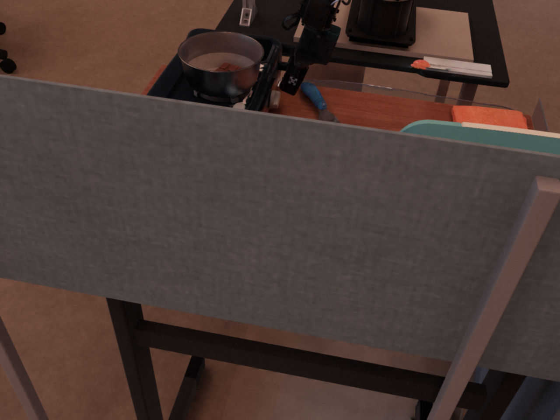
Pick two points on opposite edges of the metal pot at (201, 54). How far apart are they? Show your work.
Physical size ≈ 10.4 cm
Edges: (182, 64), (260, 64)
Size in the image = 260 - 182 = 78 px
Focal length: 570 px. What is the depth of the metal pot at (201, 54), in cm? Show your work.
Distance = focal length · physical size / size in the image = 570 · 10.4 / 78 = 76.0 cm
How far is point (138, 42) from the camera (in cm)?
252.4
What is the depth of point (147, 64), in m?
2.39
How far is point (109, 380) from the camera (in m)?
1.30
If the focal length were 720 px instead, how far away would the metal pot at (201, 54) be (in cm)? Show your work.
Distance = focal length · physical size / size in the image = 720 · 10.4 / 78 = 96.0 cm
